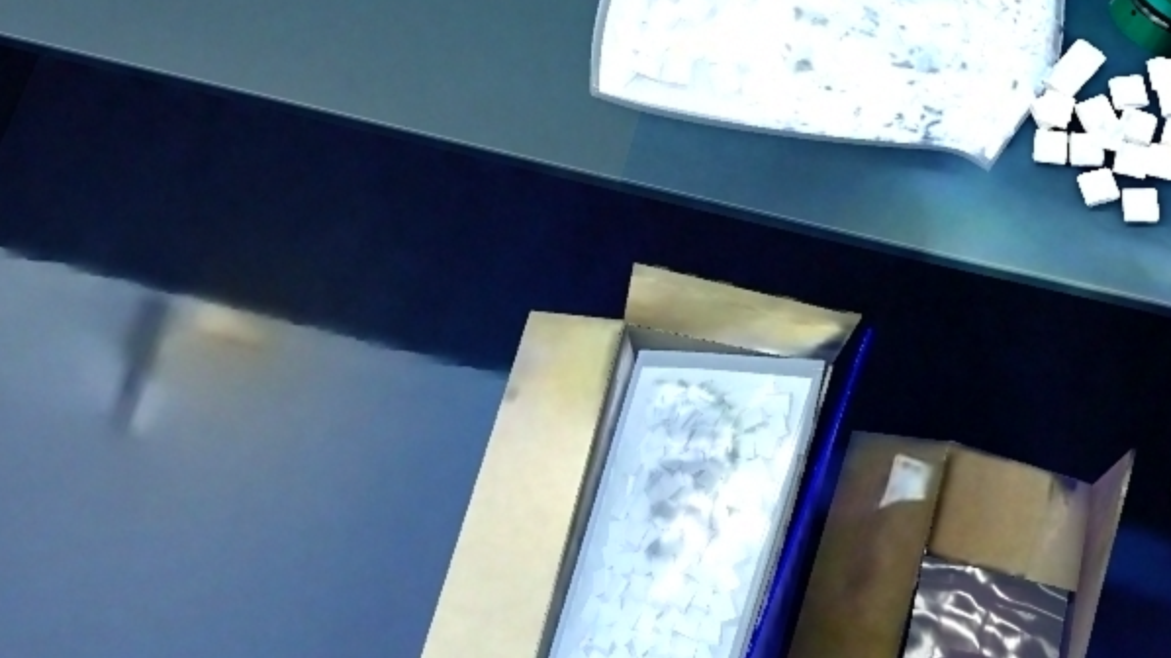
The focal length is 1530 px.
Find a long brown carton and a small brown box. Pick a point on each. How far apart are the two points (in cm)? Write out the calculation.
Long brown carton: at (627, 545), depth: about 177.0 cm
Small brown box: at (903, 574), depth: about 176.1 cm
Difference in the image plane: about 32.0 cm
Depth difference = 177.0 - 176.1 = 0.9 cm
Straight-line distance = sqrt(difference in the image plane^2 + depth difference^2) = sqrt(32.0^2 + 0.9^2) = 32.0 cm
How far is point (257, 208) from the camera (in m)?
2.369
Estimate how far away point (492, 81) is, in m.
1.606
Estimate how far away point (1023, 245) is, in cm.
153.8
